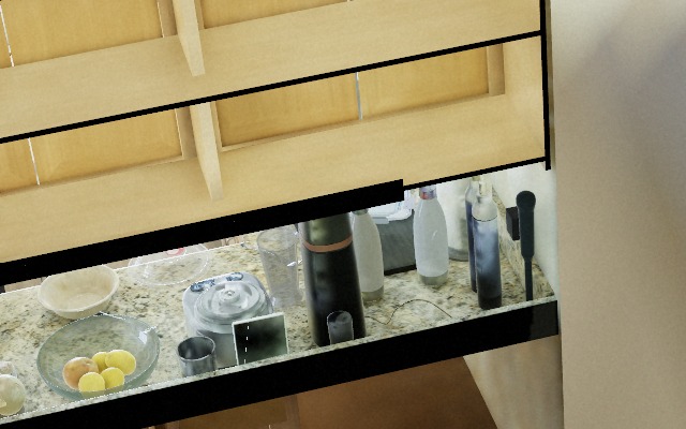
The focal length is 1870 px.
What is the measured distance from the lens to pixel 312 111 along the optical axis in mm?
4371

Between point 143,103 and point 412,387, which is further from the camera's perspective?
point 412,387

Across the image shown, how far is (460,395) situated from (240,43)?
182.6 centimetres

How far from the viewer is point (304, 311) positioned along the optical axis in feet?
15.292

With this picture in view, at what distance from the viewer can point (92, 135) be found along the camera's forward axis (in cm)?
426.8

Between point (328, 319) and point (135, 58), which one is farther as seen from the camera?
point (328, 319)

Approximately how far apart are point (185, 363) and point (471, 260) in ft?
2.517

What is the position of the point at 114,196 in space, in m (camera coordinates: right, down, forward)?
(-0.517, -0.040, 4.230)

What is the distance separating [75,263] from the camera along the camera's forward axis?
4065 mm

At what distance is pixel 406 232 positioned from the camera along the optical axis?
4.875 meters

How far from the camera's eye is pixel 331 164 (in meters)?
4.259

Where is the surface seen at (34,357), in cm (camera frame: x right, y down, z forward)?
(-75.9, 35.2, 460.6)

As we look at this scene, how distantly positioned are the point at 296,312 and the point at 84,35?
0.947m

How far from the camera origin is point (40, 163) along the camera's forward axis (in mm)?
4275

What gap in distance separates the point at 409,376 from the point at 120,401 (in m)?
1.546

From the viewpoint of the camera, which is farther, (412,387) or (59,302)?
(412,387)

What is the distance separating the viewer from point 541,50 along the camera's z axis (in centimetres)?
405.6
